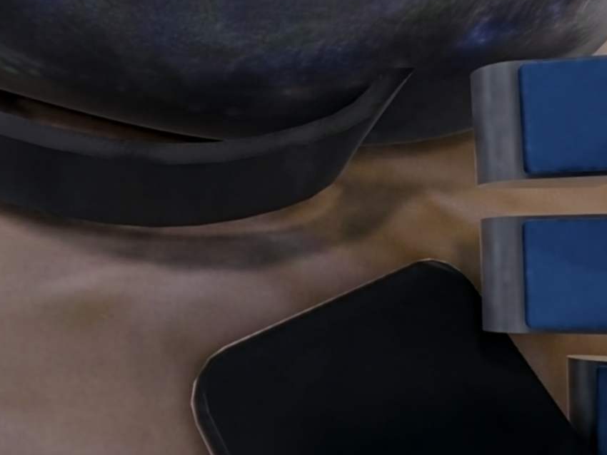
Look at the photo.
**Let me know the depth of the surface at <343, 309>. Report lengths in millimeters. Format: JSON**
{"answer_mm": 139}

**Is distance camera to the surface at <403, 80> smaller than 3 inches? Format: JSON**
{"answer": false}

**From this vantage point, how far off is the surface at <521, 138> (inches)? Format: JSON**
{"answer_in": 4.9}

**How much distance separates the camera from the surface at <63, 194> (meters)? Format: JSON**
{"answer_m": 0.134}

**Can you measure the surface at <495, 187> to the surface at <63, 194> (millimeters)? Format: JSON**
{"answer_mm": 94}

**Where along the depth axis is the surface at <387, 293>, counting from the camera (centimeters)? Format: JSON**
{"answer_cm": 14.5}

